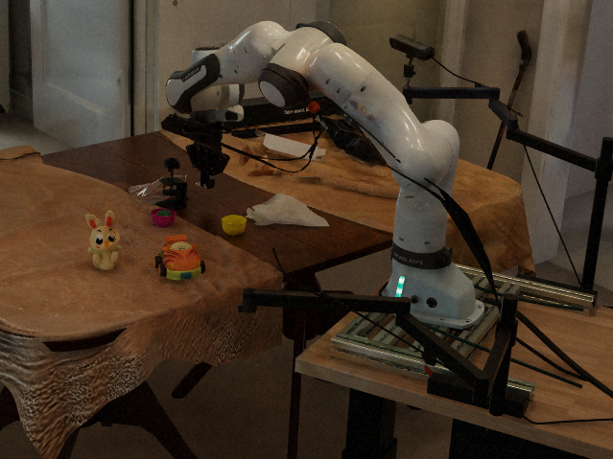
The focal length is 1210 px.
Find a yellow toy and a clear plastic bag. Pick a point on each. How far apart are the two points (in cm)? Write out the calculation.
Yellow toy: pixel (107, 237), depth ≈ 258.4 cm
Clear plastic bag: pixel (141, 193), depth ≈ 301.2 cm
Difference in the image plane ≈ 10.7 cm
Depth difference = 301.2 − 258.4 = 42.8 cm
Distance = √(difference in the image plane² + depth difference²) = √(10.7² + 42.8²) = 44.1 cm
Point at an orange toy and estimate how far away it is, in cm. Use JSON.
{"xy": [176, 260], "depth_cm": 257.8}
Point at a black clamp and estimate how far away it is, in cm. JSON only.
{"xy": [177, 192], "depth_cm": 299.7}
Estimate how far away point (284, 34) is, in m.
2.553
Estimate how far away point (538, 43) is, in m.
4.513
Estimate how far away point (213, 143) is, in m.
2.973
